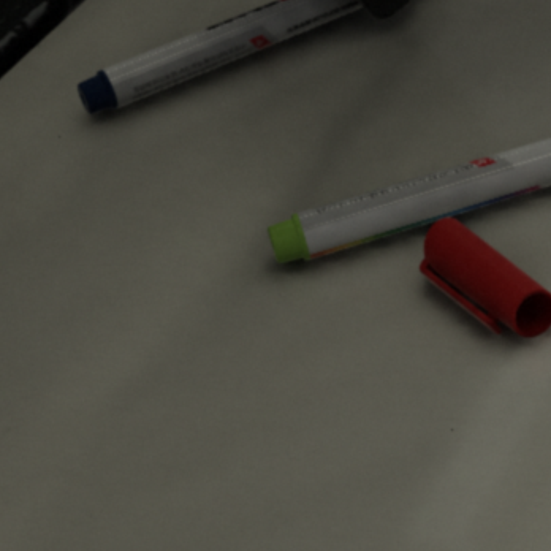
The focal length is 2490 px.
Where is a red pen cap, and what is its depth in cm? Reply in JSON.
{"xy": [509, 288], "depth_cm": 52.4}
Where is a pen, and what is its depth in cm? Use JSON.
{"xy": [314, 10], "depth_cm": 67.8}
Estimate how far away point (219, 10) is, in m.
0.710
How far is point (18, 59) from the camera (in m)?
0.711
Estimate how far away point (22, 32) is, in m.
0.714
